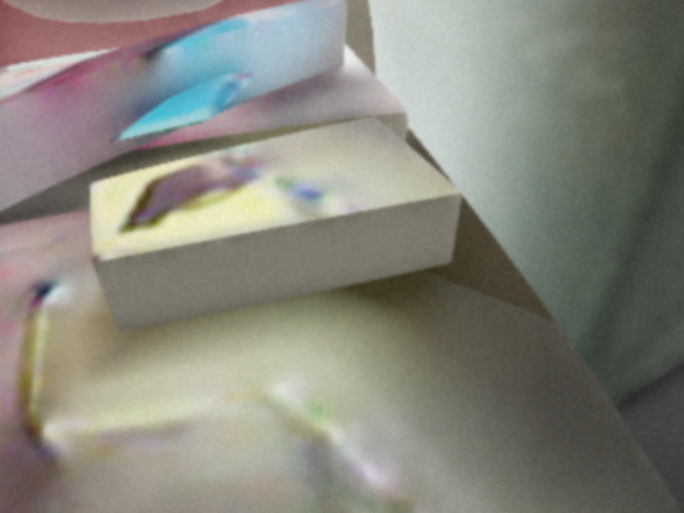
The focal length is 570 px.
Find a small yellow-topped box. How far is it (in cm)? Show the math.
Location: (337, 192)
Edges: (92, 258), (448, 182)
Apparent size = sqrt((448 - 92)**2 + (258 - 182)**2) = 364 px
True size ~ 7.7 cm
Distance from the camera = focal length * true size / apparent size = 570 * 7.7 / 364 = 12.1 cm
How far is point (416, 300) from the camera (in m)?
0.132
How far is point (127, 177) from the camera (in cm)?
13.3
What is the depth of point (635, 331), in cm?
22.1
